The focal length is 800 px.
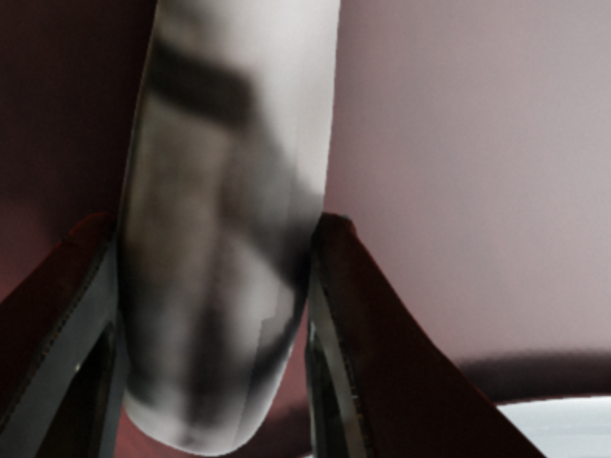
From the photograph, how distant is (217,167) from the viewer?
0.085 meters

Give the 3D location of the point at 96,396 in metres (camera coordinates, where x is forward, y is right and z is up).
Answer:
(0.095, -0.025, -0.020)

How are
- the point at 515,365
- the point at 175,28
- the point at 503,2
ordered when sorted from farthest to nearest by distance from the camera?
the point at 515,365 → the point at 503,2 → the point at 175,28

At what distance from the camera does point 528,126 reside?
0.112 metres

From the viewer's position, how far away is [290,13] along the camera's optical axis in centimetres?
7.7

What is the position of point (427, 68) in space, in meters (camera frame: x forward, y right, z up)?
(0.106, 0.016, 0.021)

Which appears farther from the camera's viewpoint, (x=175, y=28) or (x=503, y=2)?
(x=503, y=2)

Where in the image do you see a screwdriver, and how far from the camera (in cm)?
[217, 130], 8.3 cm

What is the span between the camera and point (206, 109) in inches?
3.23

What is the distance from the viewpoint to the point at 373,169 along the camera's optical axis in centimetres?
11.5

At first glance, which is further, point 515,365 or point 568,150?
point 515,365

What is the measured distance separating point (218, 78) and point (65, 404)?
44mm

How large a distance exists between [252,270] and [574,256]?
0.059 metres

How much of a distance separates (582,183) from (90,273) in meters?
0.072

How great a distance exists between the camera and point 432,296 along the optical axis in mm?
130

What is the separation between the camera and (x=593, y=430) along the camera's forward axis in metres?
0.149

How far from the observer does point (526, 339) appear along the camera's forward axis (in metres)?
0.137

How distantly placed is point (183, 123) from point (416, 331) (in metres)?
0.032
